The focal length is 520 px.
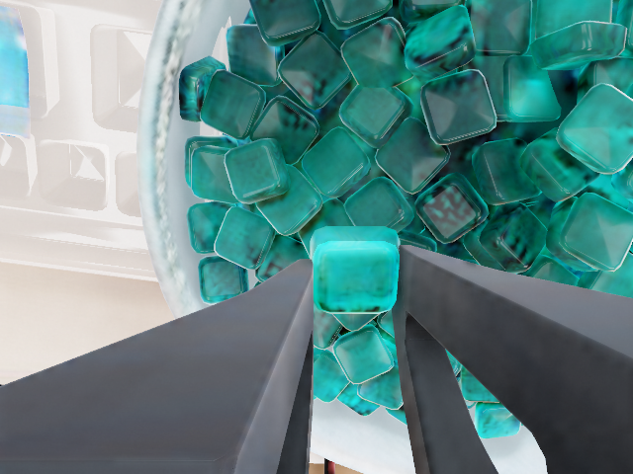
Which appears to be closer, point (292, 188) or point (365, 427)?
point (292, 188)

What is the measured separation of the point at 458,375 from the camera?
0.579 ft

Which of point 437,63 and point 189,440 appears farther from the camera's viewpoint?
point 437,63

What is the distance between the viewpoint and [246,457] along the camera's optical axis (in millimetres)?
27

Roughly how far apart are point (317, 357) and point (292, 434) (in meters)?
0.105

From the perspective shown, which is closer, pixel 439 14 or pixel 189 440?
pixel 189 440

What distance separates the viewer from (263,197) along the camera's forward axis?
0.146m

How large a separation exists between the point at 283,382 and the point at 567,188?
104 mm

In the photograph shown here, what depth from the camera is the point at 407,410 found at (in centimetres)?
8.5

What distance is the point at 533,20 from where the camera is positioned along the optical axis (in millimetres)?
130

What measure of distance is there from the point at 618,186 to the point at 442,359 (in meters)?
0.070

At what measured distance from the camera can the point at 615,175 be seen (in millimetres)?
122

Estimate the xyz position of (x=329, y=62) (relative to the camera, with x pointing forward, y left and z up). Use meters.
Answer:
(0.138, -0.004, 0.046)

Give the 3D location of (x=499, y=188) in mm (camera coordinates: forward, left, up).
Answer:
(130, -45, 12)

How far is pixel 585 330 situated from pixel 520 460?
7.84 inches

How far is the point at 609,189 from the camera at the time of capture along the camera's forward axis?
138 mm

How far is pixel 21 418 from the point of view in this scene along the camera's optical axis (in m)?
0.028

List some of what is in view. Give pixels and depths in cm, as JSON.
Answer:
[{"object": "turquoise block", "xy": [361, 269], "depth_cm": 9.1}]
